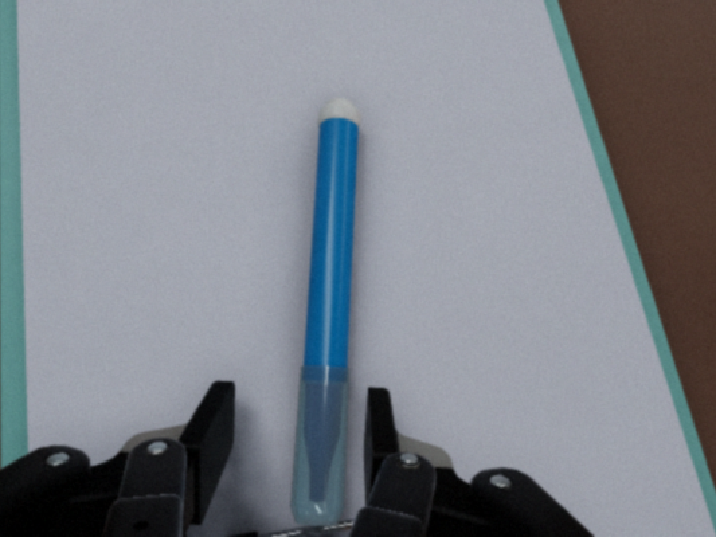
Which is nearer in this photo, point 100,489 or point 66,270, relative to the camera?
point 100,489

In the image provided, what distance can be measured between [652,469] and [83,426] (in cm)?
18.3

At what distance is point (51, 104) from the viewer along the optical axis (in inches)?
7.97

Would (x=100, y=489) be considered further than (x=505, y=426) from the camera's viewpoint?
No

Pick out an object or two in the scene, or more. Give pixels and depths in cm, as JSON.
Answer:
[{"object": "blue marker", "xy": [324, 334], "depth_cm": 16.8}]

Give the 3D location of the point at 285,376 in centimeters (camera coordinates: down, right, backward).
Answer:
(3.6, -2.4, -17.9)

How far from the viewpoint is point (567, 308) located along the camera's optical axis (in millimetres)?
189

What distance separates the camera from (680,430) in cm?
17.9

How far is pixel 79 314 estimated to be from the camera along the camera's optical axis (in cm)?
18.2

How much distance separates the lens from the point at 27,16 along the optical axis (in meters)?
0.212

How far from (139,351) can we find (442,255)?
0.357 ft

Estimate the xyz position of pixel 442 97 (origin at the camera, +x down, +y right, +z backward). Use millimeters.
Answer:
(-66, 33, -209)

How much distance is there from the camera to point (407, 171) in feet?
0.657

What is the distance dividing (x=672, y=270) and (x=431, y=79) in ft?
0.375

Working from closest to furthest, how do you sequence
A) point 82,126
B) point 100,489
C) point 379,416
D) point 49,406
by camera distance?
point 100,489, point 379,416, point 49,406, point 82,126

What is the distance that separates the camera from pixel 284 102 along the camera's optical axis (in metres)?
0.206

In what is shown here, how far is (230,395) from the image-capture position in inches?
6.09

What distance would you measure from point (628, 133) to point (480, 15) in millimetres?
75
